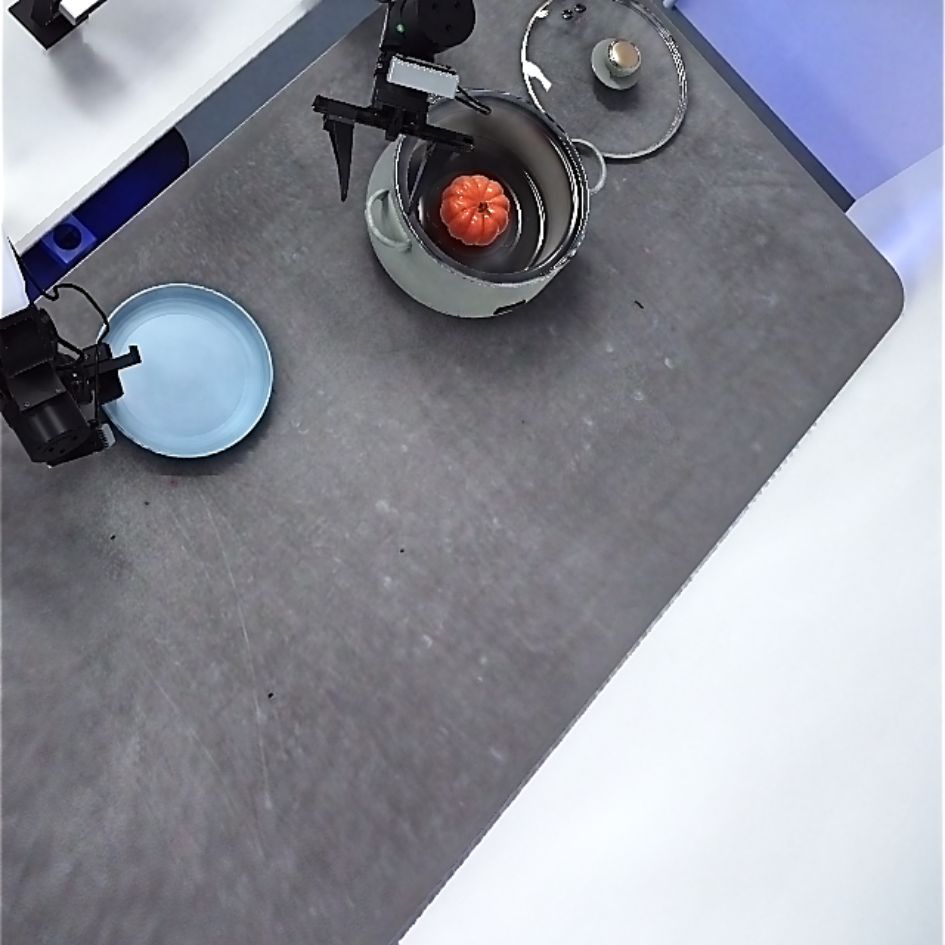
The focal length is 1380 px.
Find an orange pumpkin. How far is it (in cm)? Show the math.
Position in the image: (488, 207)
Edges: (440, 210), (509, 210)
Apparent size = 509 − 440 = 69 px
Actual size ≈ 8.1 cm
Distance from the camera = focal length × actual size / apparent size = 1380 × 8.1 / 69 = 162.0 cm
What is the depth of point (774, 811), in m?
1.074
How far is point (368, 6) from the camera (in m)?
2.563
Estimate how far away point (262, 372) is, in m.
1.559
